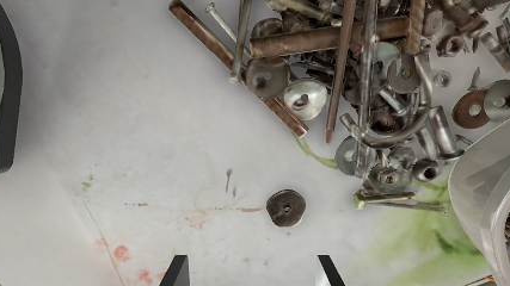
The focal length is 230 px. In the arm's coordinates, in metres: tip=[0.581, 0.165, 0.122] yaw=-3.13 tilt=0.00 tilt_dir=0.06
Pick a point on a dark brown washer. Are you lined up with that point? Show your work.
Dark brown washer: at (290, 199)
Going straight down, the gripper lands at: (252, 215)
Offset right in the image ≈ 0.031 m
Offset up in the image ≈ 0.016 m
Image right, in the arm's axes = (cos(yaw), sin(yaw)) = (cos(-3.13), sin(-3.13)) = (-1.000, -0.012)
Image up, in the arm's axes = (-sin(yaw), cos(yaw)) = (0.012, -1.000)
Move = offset right × image right + offset up × image up = 0.031 × (-1.000, -0.012) + 0.016 × (0.012, -1.000) = (-0.031, -0.016) m
Target = tip + move = (0.581, 0.165) + (-0.031, -0.016) = (0.550, 0.149) m
Length of the move = √((-0.031)² + (-0.016)²) = 0.035 m
Lined up (within 0.02 m)? 0.035 ≥ 0.02, so no
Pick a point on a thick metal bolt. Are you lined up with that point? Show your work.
Thick metal bolt: at (438, 126)
Going straight down, the gripper lands at: (252, 215)
Offset right in the image ≈ 0.138 m
Offset up in the image ≈ 0.076 m
Image right, in the arm's axes = (cos(yaw), sin(yaw)) = (cos(-3.13), sin(-3.13)) = (-1.000, -0.012)
Image up, in the arm's axes = (-sin(yaw), cos(yaw)) = (0.012, -1.000)
Move = offset right × image right + offset up × image up = 0.138 × (-1.000, -0.012) + 0.076 × (0.012, -1.000) = (-0.137, -0.078) m
Target = tip + move = (0.581, 0.165) + (-0.137, -0.078) = (0.444, 0.087) m
Length of the move = √((-0.137)² + (-0.078)²) = 0.158 m
Lined up (within 0.02 m)? 0.158 ≥ 0.02, so no
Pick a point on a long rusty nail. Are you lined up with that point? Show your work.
Long rusty nail: at (340, 60)
Going straight down, the gripper lands at: (252, 215)
Offset right in the image ≈ 0.057 m
Offset up in the image ≈ 0.121 m
Image right, in the arm's axes = (cos(yaw), sin(yaw)) = (cos(-3.13), sin(-3.13)) = (-1.000, -0.012)
Image up, in the arm's axes = (-sin(yaw), cos(yaw)) = (0.012, -1.000)
Move = offset right × image right + offset up × image up = 0.057 × (-1.000, -0.012) + 0.121 × (0.012, -1.000) = (-0.056, -0.122) m
Target = tip + move = (0.581, 0.165) + (-0.056, -0.122) = (0.525, 0.043) m
Length of the move = √((-0.056)² + (-0.122)²) = 0.134 m
Lined up (within 0.02 m)? 0.134 ≥ 0.02, so no
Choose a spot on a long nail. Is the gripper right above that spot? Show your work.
Long nail: at (244, 25)
Going straight down, the gripper lands at: (252, 215)
Offset right in the image ≈ -0.005 m
Offset up in the image ≈ 0.144 m
Image right, in the arm's axes = (cos(yaw), sin(yaw)) = (cos(-3.13), sin(-3.13)) = (-1.000, -0.012)
Image up, in the arm's axes = (-sin(yaw), cos(yaw)) = (0.012, -1.000)
Move = offset right × image right + offset up × image up = -0.005 × (-1.000, -0.012) + 0.144 × (0.012, -1.000) = (0.007, -0.144) m
Target = tip + move = (0.581, 0.165) + (0.007, -0.144) = (0.588, 0.021) m
Length of the move = √(0.007² + (-0.144)²) = 0.144 m
Lined up (within 0.02 m)? 0.144 ≥ 0.02, so no
